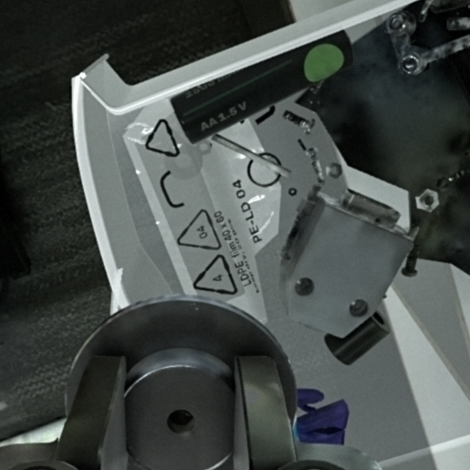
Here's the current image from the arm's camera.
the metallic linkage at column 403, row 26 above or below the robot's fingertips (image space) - Above
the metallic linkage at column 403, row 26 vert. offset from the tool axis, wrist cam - Up: 2.6 inches
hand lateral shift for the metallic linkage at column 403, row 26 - Right: 2.2 inches
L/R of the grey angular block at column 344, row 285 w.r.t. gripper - Right
